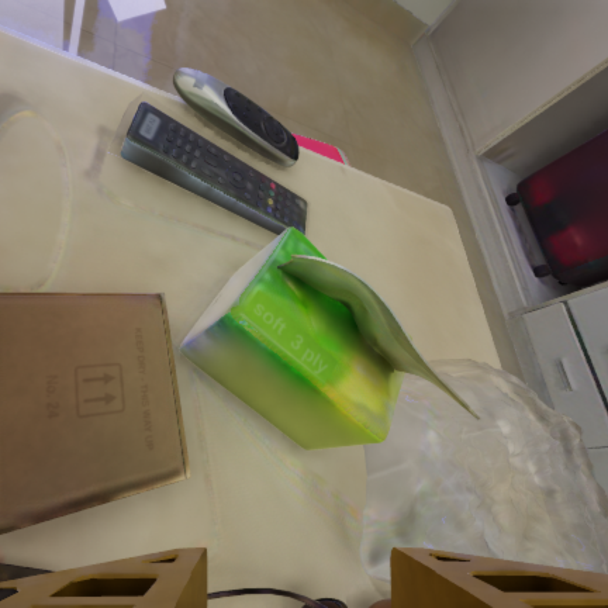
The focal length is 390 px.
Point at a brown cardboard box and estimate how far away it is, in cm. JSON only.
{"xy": [59, 404], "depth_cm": 18.7}
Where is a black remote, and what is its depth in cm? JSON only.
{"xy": [183, 154], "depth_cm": 30.4}
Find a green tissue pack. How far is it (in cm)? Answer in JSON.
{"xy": [318, 331], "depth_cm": 22.5}
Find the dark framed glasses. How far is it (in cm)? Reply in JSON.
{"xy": [294, 596], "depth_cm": 21.2}
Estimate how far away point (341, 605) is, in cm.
22.1
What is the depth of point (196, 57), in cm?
110.0
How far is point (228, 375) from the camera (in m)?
0.253
